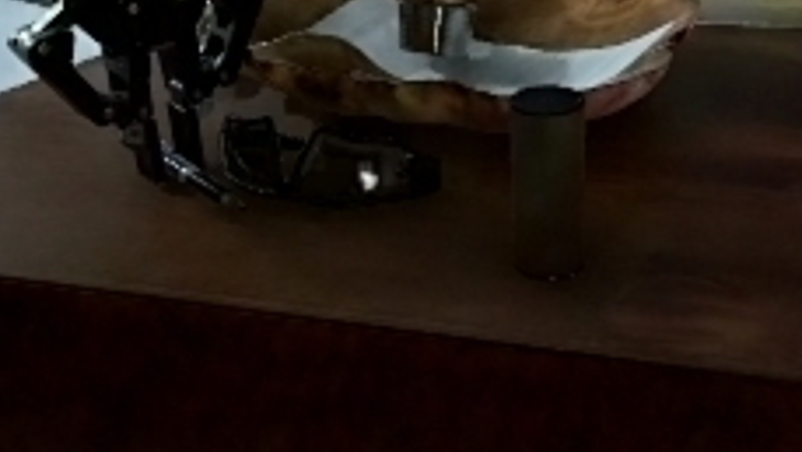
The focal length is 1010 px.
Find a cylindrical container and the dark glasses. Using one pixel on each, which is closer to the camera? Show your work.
Cylindrical container: pixel (562, 187), depth ~ 42.3 cm
Dark glasses: pixel (344, 169), depth ~ 50.6 cm
Depths: 42.3 < 50.6
Answer: cylindrical container
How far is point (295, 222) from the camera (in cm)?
50.3
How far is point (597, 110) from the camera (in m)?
0.53
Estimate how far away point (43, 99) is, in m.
0.67
